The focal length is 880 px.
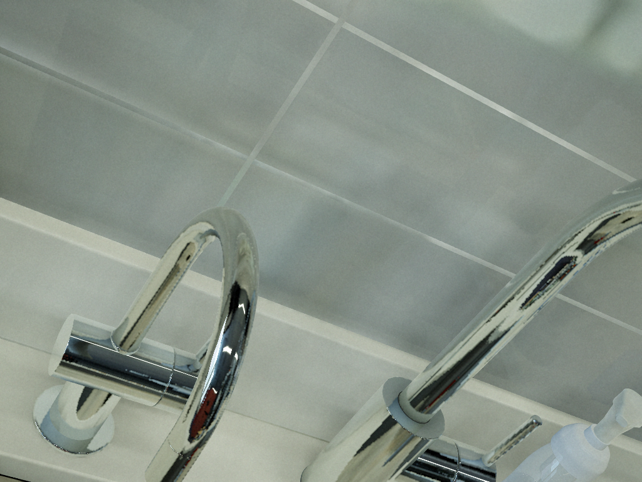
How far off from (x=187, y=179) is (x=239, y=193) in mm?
35

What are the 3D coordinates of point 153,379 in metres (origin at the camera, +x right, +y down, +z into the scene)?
(-0.104, 0.086, 0.547)

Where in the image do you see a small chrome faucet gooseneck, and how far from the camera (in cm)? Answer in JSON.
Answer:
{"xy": [233, 289], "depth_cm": 40.1}

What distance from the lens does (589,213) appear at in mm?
514

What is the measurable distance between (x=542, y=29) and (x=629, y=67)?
0.064 metres

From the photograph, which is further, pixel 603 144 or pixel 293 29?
pixel 603 144

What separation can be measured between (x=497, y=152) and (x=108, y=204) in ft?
0.821

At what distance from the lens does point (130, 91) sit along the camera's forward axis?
1.677ft

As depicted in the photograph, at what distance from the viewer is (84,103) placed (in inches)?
20.21

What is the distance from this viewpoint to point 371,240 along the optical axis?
59.9 centimetres

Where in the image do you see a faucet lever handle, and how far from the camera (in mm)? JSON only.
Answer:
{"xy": [479, 466], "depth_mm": 650}

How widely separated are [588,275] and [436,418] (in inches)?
5.99

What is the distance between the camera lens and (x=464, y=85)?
0.529 m

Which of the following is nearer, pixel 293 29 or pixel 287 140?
pixel 293 29

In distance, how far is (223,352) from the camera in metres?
0.390

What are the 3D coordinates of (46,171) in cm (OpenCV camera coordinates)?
(-16.8, -4.3, 54.0)

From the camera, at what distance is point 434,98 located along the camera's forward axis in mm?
533

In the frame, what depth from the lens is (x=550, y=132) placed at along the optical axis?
557 millimetres

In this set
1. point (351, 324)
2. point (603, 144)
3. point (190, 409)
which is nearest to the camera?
point (190, 409)

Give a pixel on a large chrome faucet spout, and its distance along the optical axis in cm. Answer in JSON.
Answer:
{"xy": [492, 323], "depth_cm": 55.9}
